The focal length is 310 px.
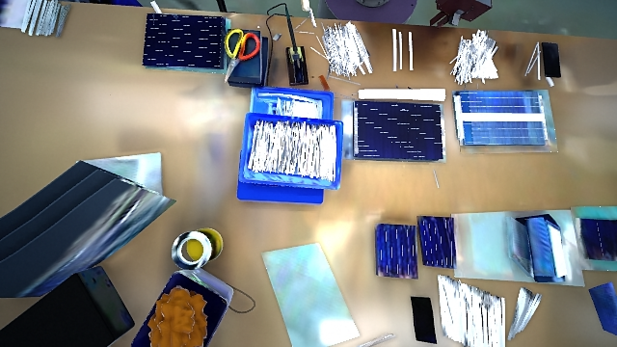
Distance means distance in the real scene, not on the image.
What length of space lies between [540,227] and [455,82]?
0.621 metres

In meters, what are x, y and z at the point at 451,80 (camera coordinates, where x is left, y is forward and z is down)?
(-0.564, 1.230, -0.367)

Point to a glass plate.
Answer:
(305,277)

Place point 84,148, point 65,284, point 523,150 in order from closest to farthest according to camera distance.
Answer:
point 65,284 → point 84,148 → point 523,150

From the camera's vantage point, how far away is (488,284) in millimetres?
1114

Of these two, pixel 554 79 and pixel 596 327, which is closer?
pixel 596 327

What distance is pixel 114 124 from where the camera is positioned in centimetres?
111.2

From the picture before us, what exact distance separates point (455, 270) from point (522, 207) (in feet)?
1.167

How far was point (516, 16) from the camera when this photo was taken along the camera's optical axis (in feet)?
7.068

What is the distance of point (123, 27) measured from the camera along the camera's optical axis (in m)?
1.171

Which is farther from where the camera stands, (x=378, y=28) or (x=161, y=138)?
(x=378, y=28)

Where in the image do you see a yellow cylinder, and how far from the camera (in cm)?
[210, 242], 100.8 cm

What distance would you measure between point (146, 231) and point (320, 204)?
0.605 m

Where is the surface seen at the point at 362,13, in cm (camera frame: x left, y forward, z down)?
(-29.9, 174.3, -89.7)

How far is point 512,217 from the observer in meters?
1.155

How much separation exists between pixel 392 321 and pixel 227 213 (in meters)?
0.683

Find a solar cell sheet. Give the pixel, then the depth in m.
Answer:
(376, 119), 1.152 m

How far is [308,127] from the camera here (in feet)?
3.601

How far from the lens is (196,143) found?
1.122 m

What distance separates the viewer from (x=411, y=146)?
114.3 cm
